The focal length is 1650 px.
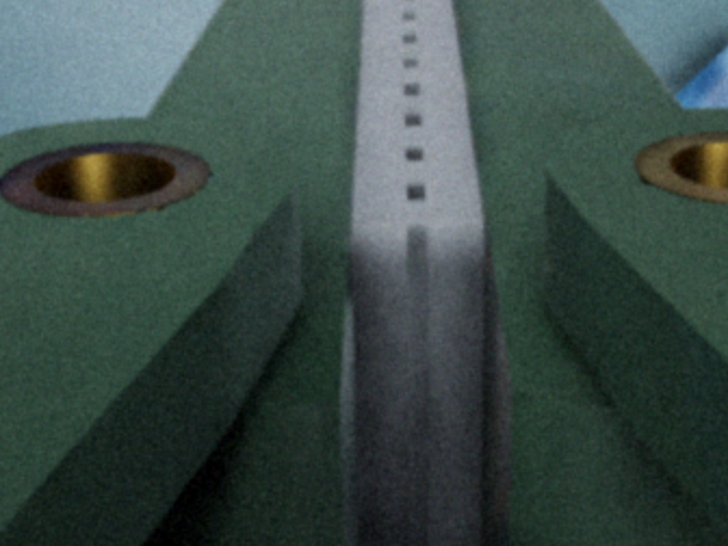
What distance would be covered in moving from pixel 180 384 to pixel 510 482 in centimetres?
1.2

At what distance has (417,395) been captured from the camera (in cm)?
6.1

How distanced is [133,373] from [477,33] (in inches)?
1.77

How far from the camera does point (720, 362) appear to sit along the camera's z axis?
0.118 feet

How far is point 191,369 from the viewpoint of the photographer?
1.51 inches

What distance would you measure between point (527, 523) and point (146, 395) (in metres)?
0.014

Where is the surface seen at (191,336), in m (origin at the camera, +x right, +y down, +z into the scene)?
(-0.004, 0.001, 0.038)

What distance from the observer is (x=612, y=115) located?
0.215 feet

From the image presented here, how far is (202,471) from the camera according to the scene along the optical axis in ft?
0.144

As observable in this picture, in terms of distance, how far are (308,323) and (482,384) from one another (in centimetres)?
1.3

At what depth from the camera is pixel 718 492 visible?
3.7 centimetres

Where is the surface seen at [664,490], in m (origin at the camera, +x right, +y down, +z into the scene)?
(0.008, 0.006, 0.044)

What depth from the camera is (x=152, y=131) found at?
0.165ft

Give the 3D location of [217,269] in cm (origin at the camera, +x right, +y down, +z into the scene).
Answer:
(-0.4, 0.0, 4.0)

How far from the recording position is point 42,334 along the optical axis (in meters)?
0.037

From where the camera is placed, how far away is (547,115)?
66mm
